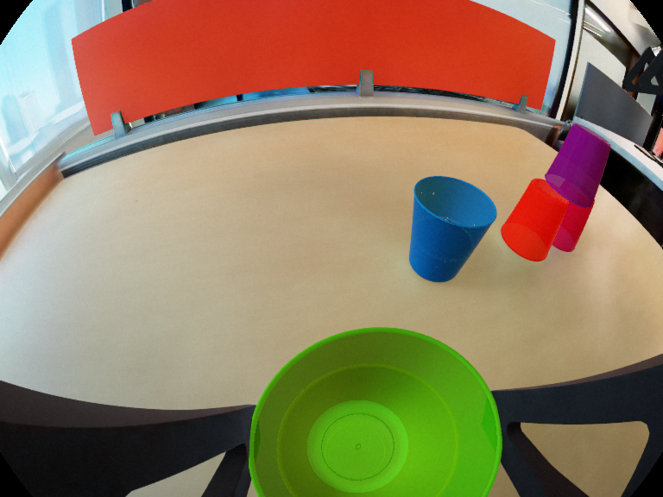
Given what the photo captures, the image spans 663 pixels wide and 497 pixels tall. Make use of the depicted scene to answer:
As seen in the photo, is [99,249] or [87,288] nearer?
[87,288]

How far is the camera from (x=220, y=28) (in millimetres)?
431

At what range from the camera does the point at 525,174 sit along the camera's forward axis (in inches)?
17.22

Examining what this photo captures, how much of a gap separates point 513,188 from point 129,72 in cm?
89.0

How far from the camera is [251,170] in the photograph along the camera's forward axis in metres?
0.415

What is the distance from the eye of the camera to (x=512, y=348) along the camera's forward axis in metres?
0.193

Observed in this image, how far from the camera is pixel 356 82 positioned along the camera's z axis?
0.601 m

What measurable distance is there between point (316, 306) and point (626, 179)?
1260 millimetres

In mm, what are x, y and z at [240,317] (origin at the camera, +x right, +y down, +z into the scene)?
(-81, 61, 223)

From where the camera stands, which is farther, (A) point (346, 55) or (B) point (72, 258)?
(A) point (346, 55)

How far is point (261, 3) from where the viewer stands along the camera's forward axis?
413 millimetres

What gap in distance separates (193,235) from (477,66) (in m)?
0.864

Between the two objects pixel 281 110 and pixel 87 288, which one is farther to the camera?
pixel 281 110

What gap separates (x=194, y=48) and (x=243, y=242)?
537 mm

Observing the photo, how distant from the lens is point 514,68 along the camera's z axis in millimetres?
598

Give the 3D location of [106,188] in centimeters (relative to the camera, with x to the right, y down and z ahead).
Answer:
(-47.2, -12.6, 41.4)

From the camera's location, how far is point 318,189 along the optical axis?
36.8cm
